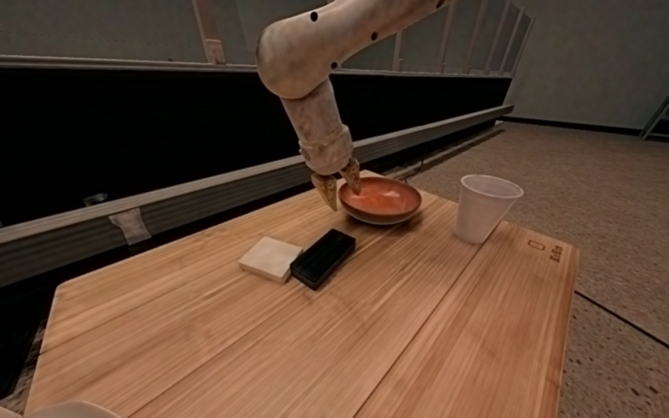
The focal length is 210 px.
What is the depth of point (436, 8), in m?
0.241
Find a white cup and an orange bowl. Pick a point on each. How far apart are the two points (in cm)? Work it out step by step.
White cup: at (475, 196), depth ≈ 39.3 cm
Orange bowl: at (372, 202), depth ≈ 57.5 cm
Gap in the image plane ≈ 16.1 cm
Depth gap = 57.5 - 39.3 = 18.2 cm
Total distance = √(gap in the image plane² + depth gap²) = √(16.1² + 18.2²) = 24.3 cm
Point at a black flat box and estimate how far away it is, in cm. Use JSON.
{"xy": [308, 266], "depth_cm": 35.7}
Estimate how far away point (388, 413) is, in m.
0.220
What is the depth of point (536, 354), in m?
0.268
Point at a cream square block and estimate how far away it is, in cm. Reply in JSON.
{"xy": [272, 266], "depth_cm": 36.6}
